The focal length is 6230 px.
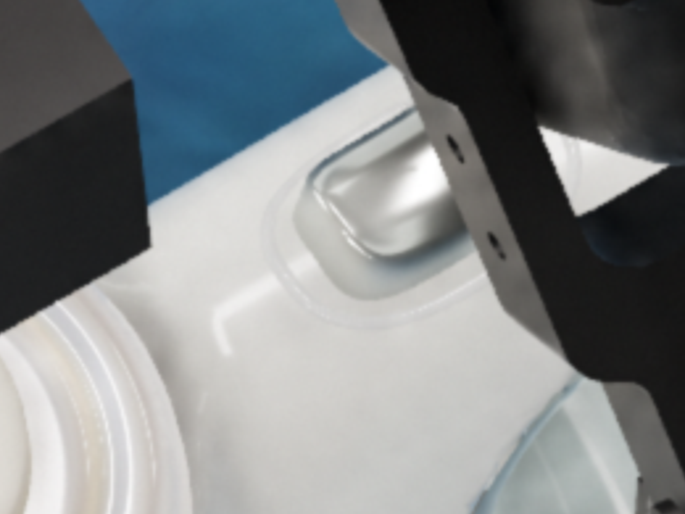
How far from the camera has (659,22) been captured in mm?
437

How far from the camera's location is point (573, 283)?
1.541 ft

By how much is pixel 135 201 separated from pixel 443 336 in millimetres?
152

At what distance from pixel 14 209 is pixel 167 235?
16.4 cm

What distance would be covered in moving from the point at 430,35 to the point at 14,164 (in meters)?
0.087

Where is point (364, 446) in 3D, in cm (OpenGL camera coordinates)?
(0.2, -1.6, -54.1)

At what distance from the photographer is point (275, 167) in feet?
1.796

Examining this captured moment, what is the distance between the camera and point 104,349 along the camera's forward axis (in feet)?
1.725

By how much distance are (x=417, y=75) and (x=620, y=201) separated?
30 millimetres

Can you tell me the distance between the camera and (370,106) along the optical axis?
1.803ft

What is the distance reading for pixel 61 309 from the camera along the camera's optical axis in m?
0.527

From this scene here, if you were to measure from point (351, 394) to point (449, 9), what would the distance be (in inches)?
3.41

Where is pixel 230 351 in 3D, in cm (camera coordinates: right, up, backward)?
(-1.0, -0.8, -53.7)

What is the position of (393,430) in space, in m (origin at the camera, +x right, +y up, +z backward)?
(0.004, -0.015, -0.542)

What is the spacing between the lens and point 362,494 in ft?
1.782

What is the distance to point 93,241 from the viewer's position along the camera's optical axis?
15.42 inches

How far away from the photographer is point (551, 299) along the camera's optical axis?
47.0cm
